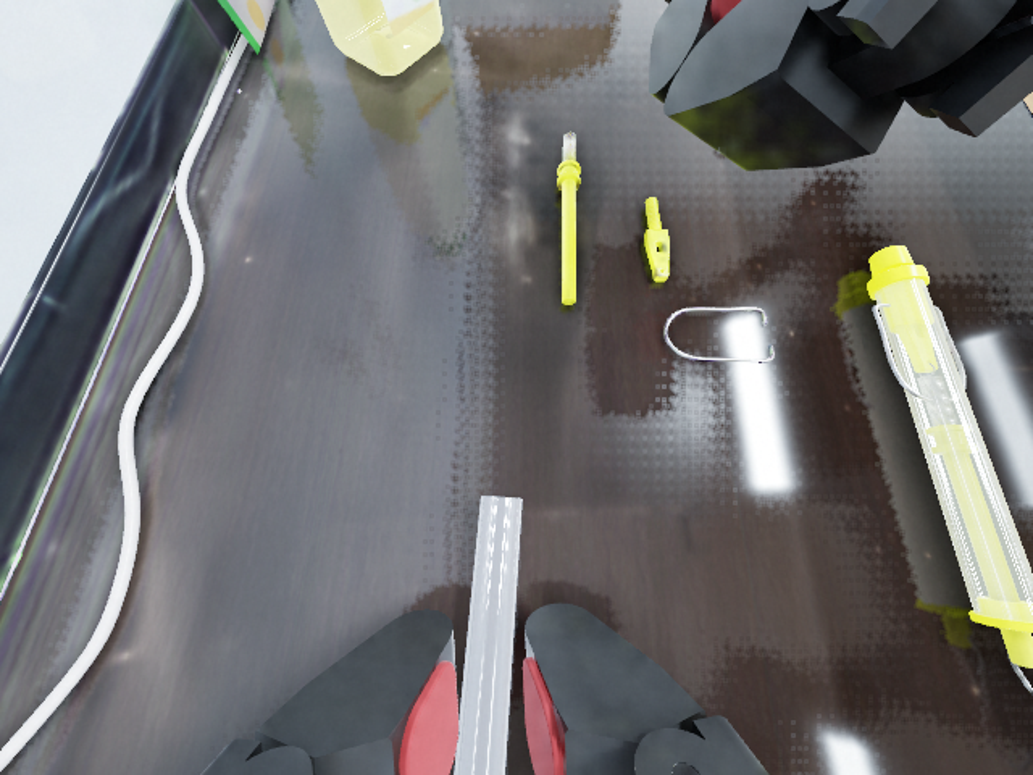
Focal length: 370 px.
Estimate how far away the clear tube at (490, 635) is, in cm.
14.8
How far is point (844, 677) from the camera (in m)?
0.149
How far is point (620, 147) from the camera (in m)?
0.246
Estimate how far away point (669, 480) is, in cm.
17.6
